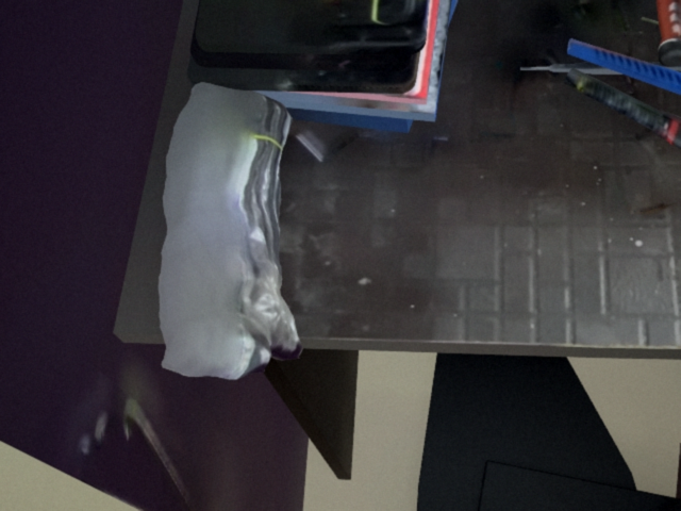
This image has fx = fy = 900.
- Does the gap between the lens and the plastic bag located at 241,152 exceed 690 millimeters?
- no
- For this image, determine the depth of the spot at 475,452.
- 1171 millimeters
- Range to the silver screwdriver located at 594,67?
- 549 millimeters
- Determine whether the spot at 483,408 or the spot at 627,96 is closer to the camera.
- the spot at 627,96
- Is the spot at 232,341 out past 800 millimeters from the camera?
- no
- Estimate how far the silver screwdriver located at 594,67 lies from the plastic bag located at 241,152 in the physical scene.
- 221 millimeters
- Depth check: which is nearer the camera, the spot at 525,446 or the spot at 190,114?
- the spot at 190,114
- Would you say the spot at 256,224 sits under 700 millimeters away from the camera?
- yes
